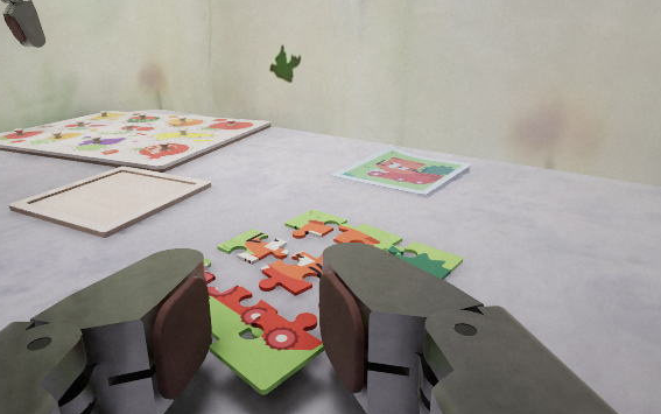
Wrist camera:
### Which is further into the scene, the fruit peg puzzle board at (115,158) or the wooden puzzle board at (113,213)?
The fruit peg puzzle board

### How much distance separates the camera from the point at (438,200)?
12.6 inches

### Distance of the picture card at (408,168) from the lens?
15.3 inches

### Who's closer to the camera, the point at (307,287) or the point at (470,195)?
The point at (307,287)

